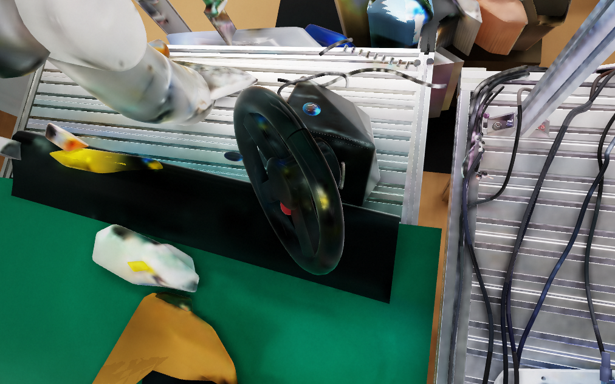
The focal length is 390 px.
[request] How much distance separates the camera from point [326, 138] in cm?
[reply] 59.0 cm.
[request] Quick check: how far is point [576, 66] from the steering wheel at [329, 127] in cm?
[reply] 31.9 cm.
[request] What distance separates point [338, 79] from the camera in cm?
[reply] 71.5 cm.
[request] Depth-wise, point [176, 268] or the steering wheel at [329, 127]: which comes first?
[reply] The steering wheel at [329, 127].
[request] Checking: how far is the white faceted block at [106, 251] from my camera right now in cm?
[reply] 75.1 cm.
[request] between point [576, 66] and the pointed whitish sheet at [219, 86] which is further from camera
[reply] The pointed whitish sheet at [219, 86].
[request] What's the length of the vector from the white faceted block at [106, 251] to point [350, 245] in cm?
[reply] 47.0 cm.
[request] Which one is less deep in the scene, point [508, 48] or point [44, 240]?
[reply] Point [44, 240].
